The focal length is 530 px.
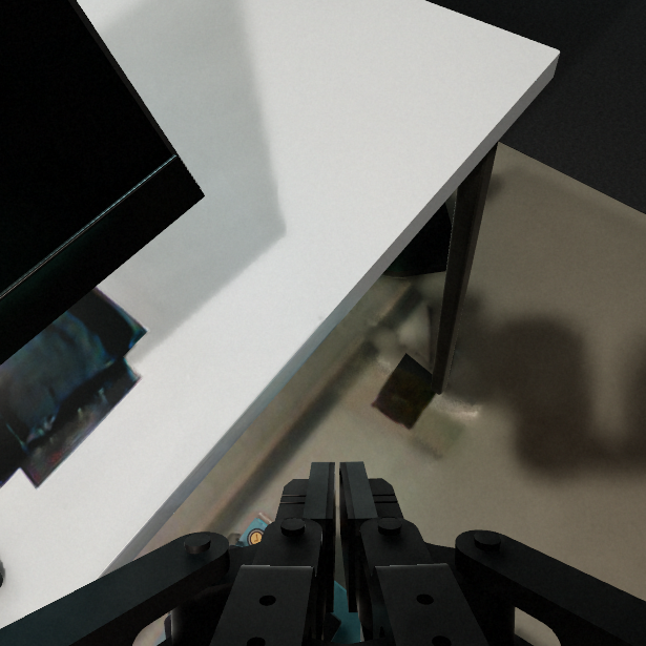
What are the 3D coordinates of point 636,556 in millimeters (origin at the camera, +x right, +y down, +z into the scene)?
(550, 410, 932)

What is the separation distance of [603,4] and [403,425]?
1342 mm

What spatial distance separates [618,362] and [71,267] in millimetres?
1108

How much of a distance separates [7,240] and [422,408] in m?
0.970

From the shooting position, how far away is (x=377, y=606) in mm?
85

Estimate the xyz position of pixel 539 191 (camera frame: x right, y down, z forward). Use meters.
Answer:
(0.522, -0.317, 1.281)

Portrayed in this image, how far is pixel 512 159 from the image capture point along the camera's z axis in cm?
133.4

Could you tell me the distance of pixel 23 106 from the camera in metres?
0.195

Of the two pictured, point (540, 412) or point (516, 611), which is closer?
point (516, 611)

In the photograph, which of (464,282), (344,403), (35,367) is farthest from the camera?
(344,403)

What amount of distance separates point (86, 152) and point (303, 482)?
0.162 metres

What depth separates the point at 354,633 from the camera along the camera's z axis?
0.914 metres

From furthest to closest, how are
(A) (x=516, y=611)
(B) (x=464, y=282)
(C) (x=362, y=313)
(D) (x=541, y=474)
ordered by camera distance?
(C) (x=362, y=313)
(D) (x=541, y=474)
(A) (x=516, y=611)
(B) (x=464, y=282)

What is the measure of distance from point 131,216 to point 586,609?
0.733 feet

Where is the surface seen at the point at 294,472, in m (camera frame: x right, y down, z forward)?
(-0.058, 0.305, 1.087)

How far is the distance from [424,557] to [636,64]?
1.685 meters

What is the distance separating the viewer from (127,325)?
1.363 ft

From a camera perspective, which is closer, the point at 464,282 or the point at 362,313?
the point at 464,282

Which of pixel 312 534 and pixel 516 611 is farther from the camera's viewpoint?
pixel 516 611

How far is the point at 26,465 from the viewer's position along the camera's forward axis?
37.8cm

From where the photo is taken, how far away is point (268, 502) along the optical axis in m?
1.069

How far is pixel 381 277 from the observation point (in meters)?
1.247

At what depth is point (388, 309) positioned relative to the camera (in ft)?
3.970
